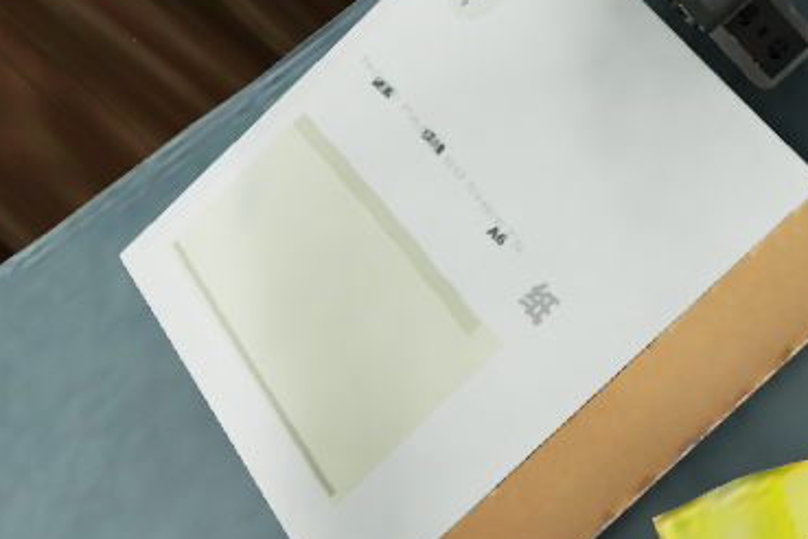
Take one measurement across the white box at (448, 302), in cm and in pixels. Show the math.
True size ≈ 17.4 cm
Opposite edges: (256, 480), (707, 65)
Size in pixels = √((707 − 256)² + (480 − 65)²) = 613 px
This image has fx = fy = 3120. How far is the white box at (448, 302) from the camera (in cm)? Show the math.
Distance from the camera = focal length × true size ÷ size in pixels = 3120 × 17.4 ÷ 613 = 88.6 cm
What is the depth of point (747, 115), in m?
0.85
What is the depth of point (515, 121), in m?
0.92
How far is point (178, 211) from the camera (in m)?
1.01
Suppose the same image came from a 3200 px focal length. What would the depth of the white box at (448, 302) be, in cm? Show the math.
Distance from the camera = focal length × true size ÷ size in pixels = 3200 × 17.4 ÷ 613 = 90.8 cm
